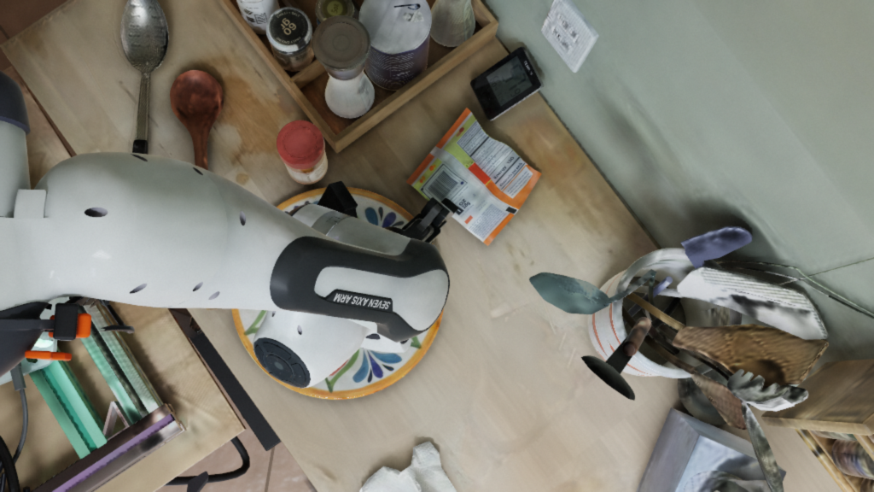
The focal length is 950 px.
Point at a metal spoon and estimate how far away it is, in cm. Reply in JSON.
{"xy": [136, 19], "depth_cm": 122.7}
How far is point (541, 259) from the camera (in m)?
1.229
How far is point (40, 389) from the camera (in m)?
1.191
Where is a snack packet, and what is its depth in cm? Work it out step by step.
Location: (480, 172)
Edge pixels: (436, 144), (517, 211)
Apparent size = √((517 - 436)² + (211 - 144)²) = 105 px
Physical size ≈ 13.3 cm
Distance from the camera = focal length · physical size / apparent size = 950 · 13.3 / 105 = 120.3 cm
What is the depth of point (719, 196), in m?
1.001
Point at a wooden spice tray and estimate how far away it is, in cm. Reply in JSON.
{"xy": [342, 135], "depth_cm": 118.8}
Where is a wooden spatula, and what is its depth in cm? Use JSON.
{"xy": [795, 355], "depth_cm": 97.7}
